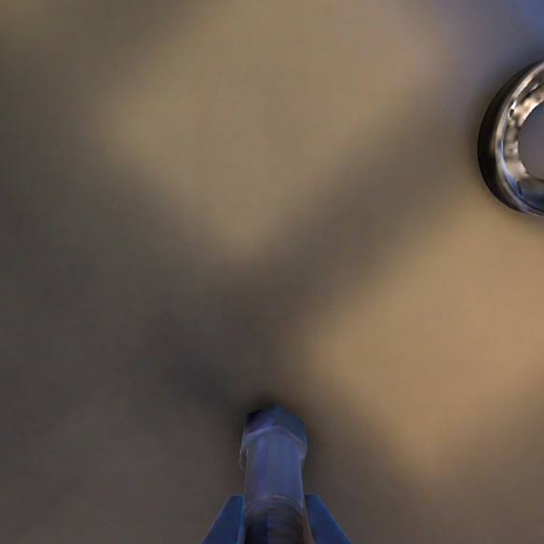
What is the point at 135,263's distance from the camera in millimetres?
119

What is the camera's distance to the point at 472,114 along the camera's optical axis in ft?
0.361

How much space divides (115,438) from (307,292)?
7.7 centimetres

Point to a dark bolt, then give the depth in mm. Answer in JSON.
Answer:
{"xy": [274, 468], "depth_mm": 107}

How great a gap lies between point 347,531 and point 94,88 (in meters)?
0.155

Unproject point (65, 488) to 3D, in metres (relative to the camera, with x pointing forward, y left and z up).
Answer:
(0.138, 0.068, -0.071)

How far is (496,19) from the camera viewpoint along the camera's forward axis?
10.5 cm

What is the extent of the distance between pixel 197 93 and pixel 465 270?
0.086 meters

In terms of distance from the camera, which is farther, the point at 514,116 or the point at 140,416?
the point at 140,416

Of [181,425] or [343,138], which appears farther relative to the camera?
[181,425]

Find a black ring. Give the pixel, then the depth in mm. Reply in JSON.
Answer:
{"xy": [496, 156], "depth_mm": 104}

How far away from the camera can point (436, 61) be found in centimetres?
10.7

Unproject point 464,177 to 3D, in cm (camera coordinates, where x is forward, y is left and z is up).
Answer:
(11.4, -5.0, 2.5)

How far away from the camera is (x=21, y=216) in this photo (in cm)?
11.5

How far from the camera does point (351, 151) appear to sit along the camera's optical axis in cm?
11.2

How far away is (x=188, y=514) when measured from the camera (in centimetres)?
14.1

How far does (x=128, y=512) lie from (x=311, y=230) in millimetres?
112

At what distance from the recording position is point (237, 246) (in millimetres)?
118
